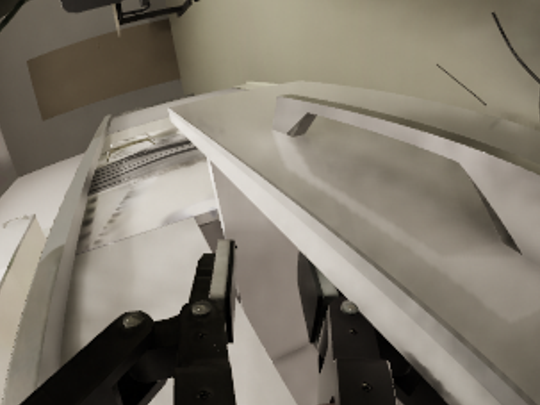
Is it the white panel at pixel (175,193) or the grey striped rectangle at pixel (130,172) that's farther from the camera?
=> grey striped rectangle
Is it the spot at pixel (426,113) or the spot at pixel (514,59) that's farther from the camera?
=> spot at pixel (514,59)
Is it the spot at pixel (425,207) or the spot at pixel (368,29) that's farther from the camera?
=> spot at pixel (368,29)
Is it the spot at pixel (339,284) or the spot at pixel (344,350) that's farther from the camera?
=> spot at pixel (339,284)
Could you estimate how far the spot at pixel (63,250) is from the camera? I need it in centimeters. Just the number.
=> 34.9
